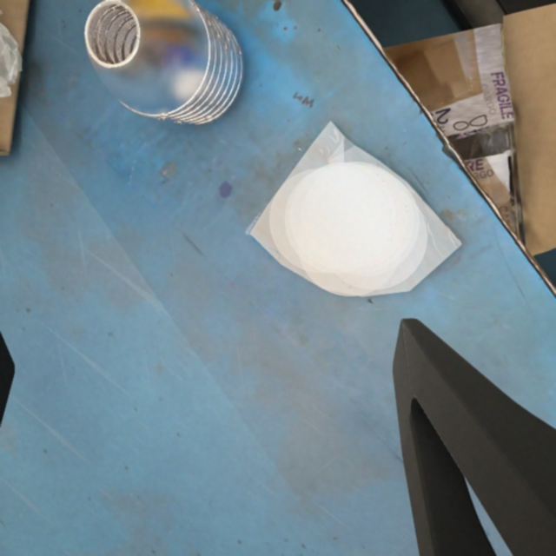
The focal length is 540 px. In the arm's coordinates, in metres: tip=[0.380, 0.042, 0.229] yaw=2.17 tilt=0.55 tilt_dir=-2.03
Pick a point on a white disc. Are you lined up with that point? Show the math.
White disc: pixel (326, 227)
Spot straight below the gripper: (365, 230)
Offset right in the image ≈ -0.025 m
Offset up in the image ≈ 0.001 m
Image right, in the arm's axes = (cos(yaw), sin(yaw)) = (cos(2.17), sin(2.17)) = (-0.564, 0.826)
Image up, in the arm's axes = (-sin(yaw), cos(yaw)) = (-0.826, -0.564)
Move = offset right * image right + offset up * image up = -0.025 * (-0.564, 0.826) + 0.001 * (-0.826, -0.564) = (0.013, -0.021) m
Target = tip + move = (0.380, 0.042) + (0.013, -0.021) = (0.393, 0.021) m
Distance to move = sqrt(0.013^2 + (-0.021)^2) = 0.025 m
Lined up (within 0.02 m)? 0.025 >= 0.02, so no
